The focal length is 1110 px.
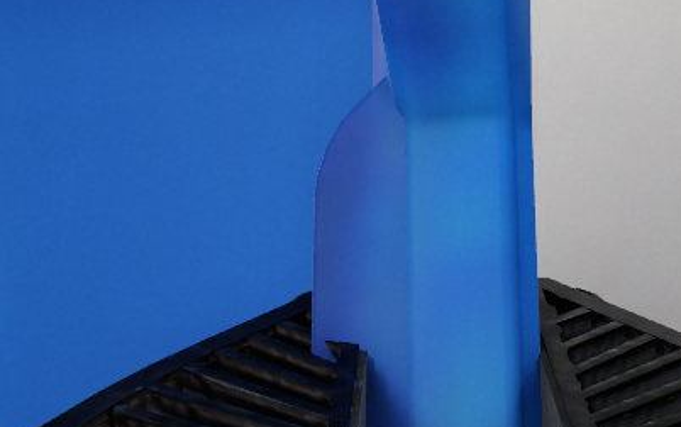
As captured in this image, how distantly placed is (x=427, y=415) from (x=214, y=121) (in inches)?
3.75

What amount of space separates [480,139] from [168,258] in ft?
0.294

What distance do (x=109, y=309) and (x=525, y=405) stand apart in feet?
0.324

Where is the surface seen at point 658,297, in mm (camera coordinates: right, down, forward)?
(74, 19, 254)

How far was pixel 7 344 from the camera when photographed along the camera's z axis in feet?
0.586

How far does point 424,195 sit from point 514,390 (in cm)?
1.8

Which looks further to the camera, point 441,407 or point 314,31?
point 314,31

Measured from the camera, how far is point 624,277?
0.257m

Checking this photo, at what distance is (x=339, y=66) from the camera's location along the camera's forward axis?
0.565 ft

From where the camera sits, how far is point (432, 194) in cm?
9.4

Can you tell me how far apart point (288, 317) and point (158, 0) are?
0.324ft

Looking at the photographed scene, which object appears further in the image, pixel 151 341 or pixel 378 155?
pixel 151 341

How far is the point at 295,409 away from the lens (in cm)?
8.3

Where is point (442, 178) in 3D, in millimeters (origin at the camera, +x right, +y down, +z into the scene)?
(9, -3, 94)

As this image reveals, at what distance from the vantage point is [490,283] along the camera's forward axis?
0.299 ft

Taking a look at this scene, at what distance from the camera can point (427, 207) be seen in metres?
0.094

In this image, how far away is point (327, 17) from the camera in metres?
0.174

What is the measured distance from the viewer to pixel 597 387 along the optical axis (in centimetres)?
8.5

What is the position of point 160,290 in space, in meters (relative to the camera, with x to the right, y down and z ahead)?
(-0.028, 0.012, 0.173)
